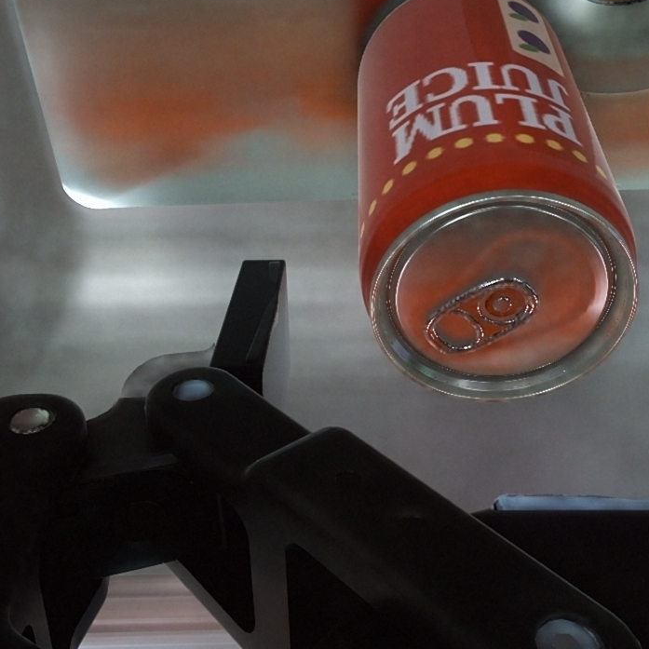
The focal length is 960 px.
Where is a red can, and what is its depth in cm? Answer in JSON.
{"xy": [469, 91], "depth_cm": 20.2}
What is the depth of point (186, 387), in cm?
11.7
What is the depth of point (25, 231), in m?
0.30
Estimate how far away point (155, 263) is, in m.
0.31
